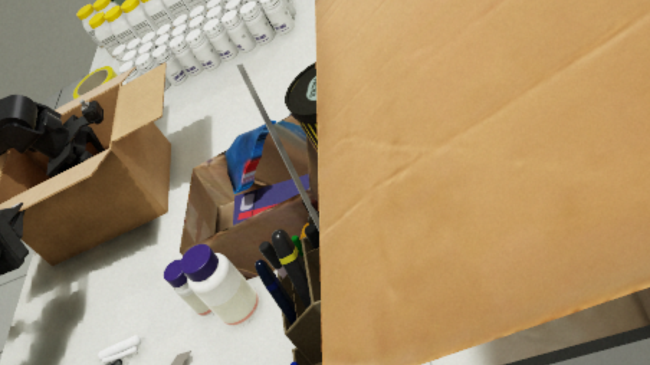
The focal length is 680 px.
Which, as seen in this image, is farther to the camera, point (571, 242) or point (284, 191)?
point (284, 191)

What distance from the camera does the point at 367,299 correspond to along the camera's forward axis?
39.1 centimetres

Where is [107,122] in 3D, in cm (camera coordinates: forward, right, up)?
(116.8, -38.3, 10.5)

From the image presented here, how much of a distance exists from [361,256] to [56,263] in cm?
86.1

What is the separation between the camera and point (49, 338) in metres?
1.00

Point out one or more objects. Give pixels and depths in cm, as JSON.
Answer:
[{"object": "purple cap bottle", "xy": [220, 296], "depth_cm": 80.9}]

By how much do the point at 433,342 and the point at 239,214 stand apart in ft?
2.09

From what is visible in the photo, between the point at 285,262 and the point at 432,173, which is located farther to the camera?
the point at 285,262

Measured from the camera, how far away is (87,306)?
101.1cm

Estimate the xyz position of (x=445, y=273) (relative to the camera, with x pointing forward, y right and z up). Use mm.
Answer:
(351, 61, -47)

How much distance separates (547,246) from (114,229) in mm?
899

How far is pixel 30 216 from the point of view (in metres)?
1.05

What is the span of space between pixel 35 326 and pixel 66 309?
62 millimetres

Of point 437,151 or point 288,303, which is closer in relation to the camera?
point 437,151

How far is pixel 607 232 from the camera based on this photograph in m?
0.29

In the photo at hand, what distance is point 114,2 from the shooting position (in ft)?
5.59

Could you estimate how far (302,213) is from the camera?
2.684ft

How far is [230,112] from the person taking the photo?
120.4 centimetres
